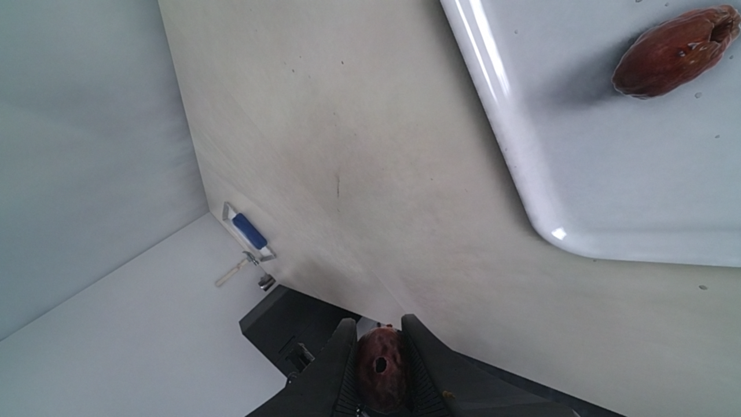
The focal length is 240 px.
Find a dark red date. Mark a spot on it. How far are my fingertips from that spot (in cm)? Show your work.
Where the fingertips would meet: at (378, 338), depth ≈ 10.7 cm
Dark red date: at (372, 392), depth ≈ 8.4 cm
Ahead = object depth - fingertip depth = 8.4 - 10.7 = -2.3 cm
Right of the fingertips ≈ -0.3 cm
Down from the fingertips ≈ 0.6 cm
Total distance = √(ahead² + right² + down²) = √((-2.3)² + (-0.3)² + 0.6²) = 2.4 cm
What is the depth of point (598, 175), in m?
0.132
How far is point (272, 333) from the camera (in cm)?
143.3
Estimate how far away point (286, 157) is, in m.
0.374
